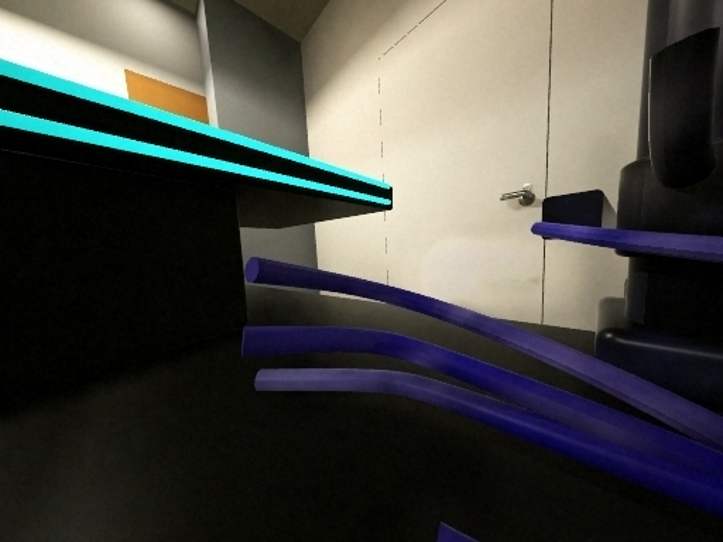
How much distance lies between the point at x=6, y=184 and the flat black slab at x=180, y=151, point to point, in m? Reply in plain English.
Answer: The straight-line distance between the point at x=6, y=184 and the flat black slab at x=180, y=151 is 0.06 m.
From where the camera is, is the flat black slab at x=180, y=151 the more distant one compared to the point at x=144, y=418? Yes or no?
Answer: Yes.
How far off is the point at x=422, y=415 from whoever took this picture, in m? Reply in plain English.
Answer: The picture puts the point at x=422, y=415 at a depth of 0.07 m.
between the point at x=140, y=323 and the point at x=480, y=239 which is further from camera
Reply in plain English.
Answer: Ranking the point at x=140, y=323 and the point at x=480, y=239 by depth, the farther comes out as the point at x=480, y=239.
